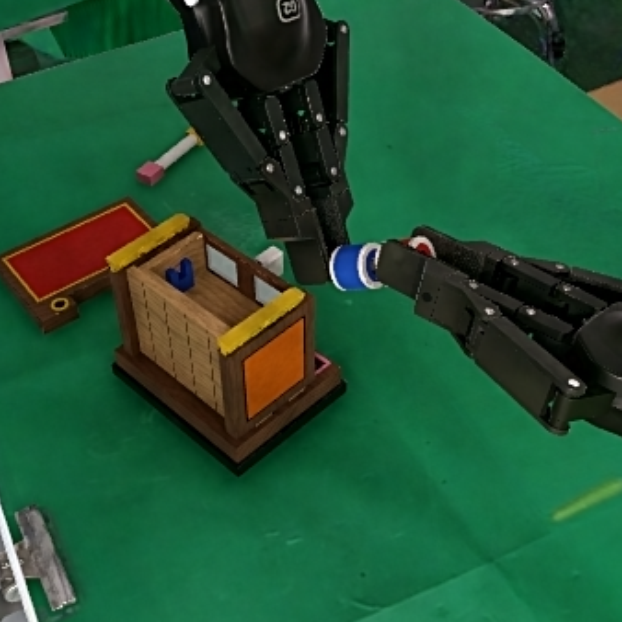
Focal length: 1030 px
The silver bulldog clip at pixel (37, 552) lies at roughly 59.9 centimeters from the camera.
In this image, the depth of the open wooden box at pixel (194, 271) is roughly 67.3 centimeters.
Relative to the camera, the orange panel at pixel (278, 332) sits at a depth of 60.4 centimeters.
The board at pixel (76, 264) sits 76.9 centimeters from the camera.
From the viewpoint of this photo, the surface at (352, 4) is 107.8 centimeters away.
Comparing the surface at (238, 413) and the surface at (422, 11), the more distant object is the surface at (422, 11).
Between the open wooden box at pixel (194, 271) and the board at pixel (76, 264), the distance is 14.0 centimeters.
